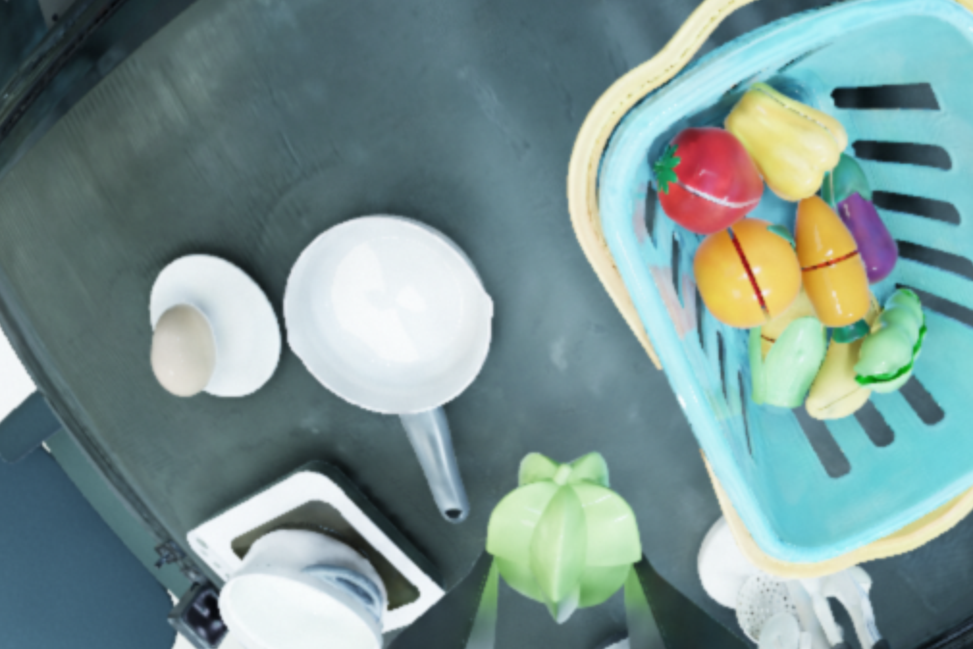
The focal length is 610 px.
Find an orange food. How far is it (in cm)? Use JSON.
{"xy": [719, 297], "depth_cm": 29.6}
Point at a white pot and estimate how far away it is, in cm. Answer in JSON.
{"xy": [305, 609], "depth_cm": 39.7}
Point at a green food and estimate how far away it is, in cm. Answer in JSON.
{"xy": [571, 509], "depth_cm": 16.6}
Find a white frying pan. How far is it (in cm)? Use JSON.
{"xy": [394, 347], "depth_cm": 36.0}
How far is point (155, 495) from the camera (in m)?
0.41
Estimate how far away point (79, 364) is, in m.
0.37
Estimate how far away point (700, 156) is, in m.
0.27
